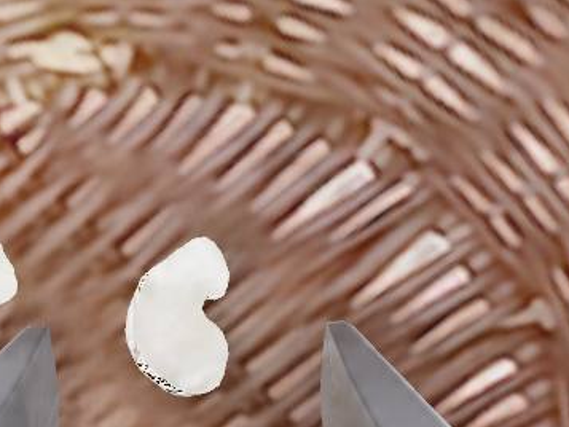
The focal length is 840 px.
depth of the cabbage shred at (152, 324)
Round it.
0.13 meters

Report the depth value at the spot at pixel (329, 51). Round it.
0.12 meters

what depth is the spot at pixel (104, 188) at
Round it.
0.13 meters

